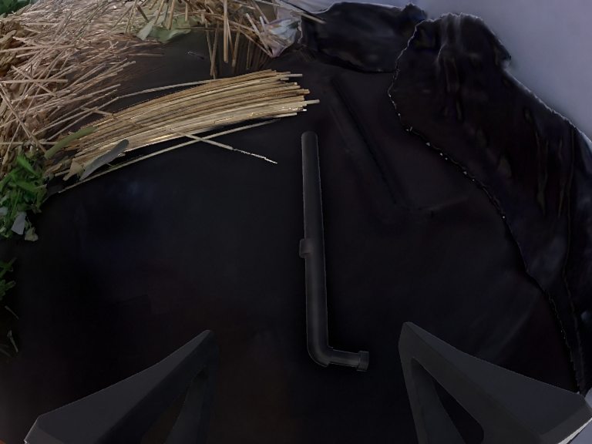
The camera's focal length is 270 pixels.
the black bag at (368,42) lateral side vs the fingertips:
right
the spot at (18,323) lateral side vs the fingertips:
left
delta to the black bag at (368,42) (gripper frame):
right by 7.5 cm, up by 18.3 cm and forward by 23.0 cm
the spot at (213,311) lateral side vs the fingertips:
left
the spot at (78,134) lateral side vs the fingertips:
left
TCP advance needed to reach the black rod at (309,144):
13.1 cm
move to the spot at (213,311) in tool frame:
left by 5.9 cm, down by 3.2 cm and forward by 5.5 cm
